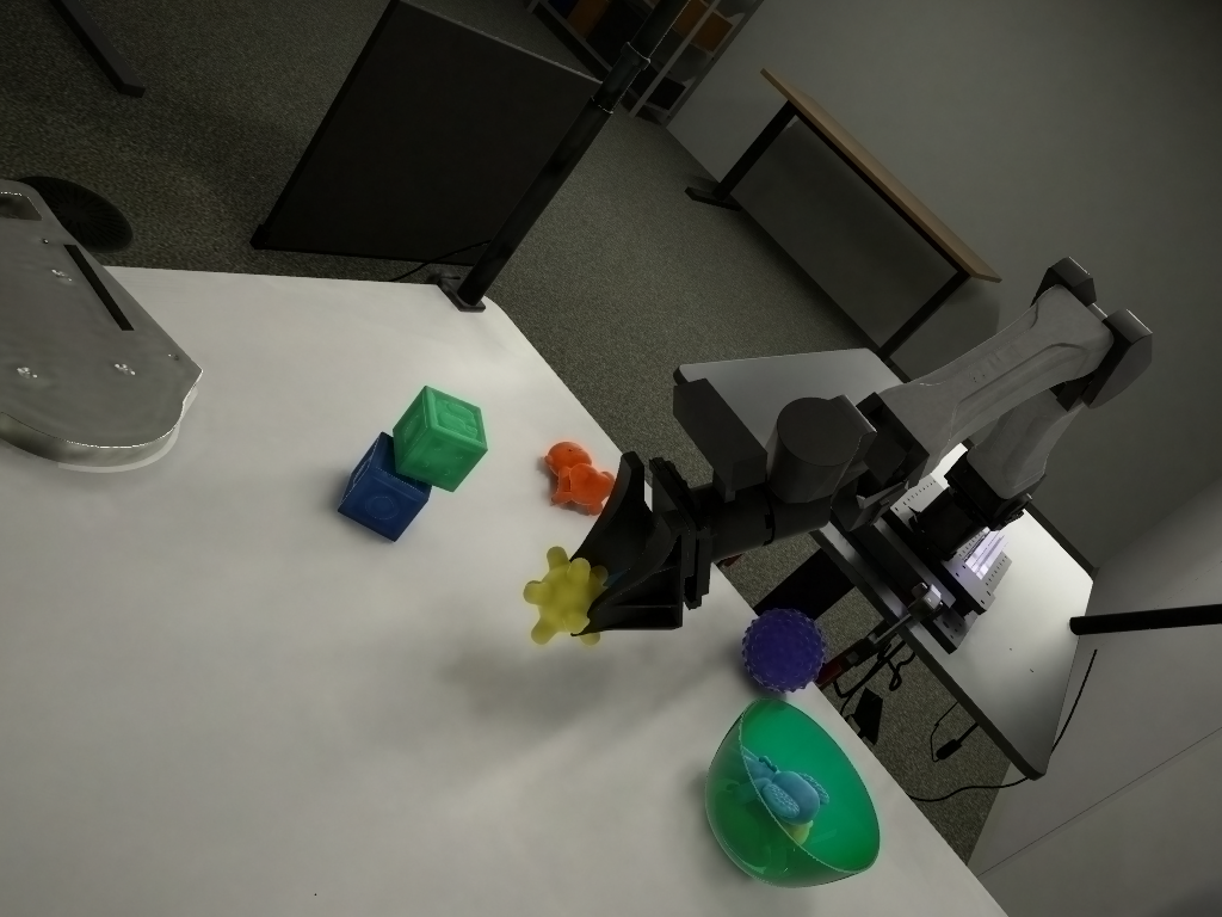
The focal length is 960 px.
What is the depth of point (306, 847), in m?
0.56
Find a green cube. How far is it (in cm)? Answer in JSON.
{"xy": [449, 435], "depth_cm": 74.4}
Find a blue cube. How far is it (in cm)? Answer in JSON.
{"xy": [382, 504], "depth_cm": 76.6}
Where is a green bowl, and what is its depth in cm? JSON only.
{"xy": [764, 856], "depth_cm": 72.5}
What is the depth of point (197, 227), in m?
2.07
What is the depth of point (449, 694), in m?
0.71
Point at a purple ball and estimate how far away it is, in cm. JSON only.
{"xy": [766, 644], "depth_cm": 94.5}
